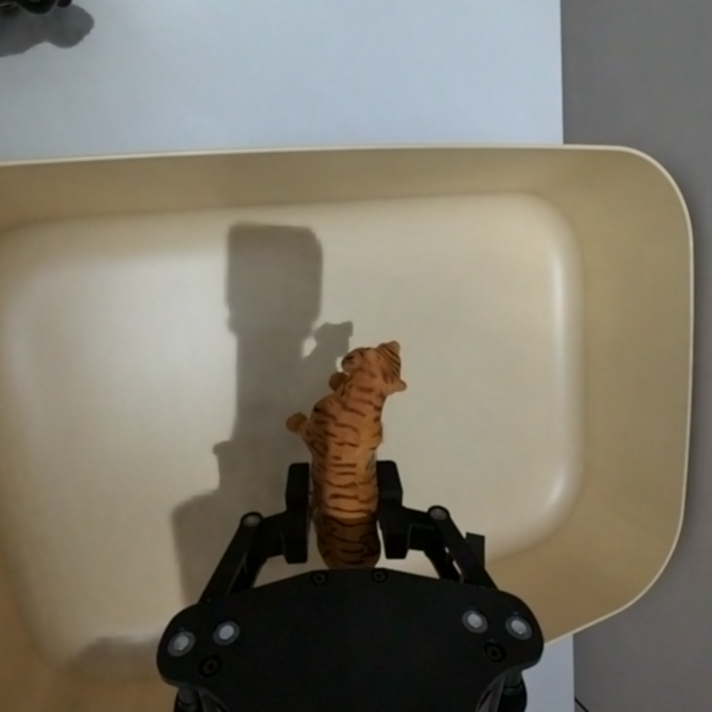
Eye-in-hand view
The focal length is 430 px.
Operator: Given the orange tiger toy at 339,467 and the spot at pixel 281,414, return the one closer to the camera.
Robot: The orange tiger toy at 339,467 is the nearer one.
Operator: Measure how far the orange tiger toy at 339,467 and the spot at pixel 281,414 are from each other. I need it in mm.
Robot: That's roughly 106 mm.
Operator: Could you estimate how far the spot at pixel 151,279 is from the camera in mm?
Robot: About 212 mm.
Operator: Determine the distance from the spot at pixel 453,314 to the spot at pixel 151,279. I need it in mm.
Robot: Close to 173 mm.
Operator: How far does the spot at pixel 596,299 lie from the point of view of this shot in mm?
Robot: I'd estimate 276 mm.
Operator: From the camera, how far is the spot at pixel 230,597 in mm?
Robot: Its depth is about 109 mm.
